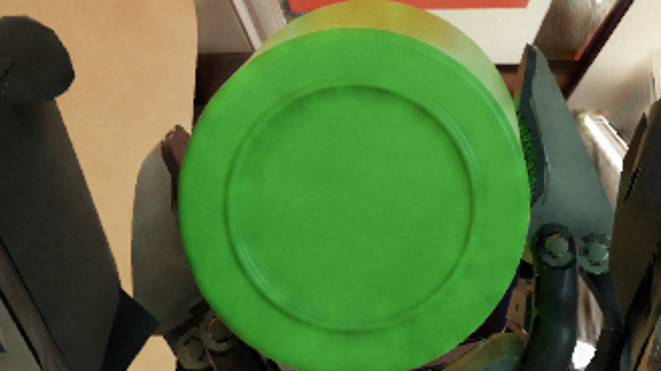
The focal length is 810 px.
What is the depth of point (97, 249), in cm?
11.6
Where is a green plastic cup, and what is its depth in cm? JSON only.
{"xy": [393, 154], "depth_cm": 12.1}
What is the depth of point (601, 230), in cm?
18.4
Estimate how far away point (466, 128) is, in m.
0.12
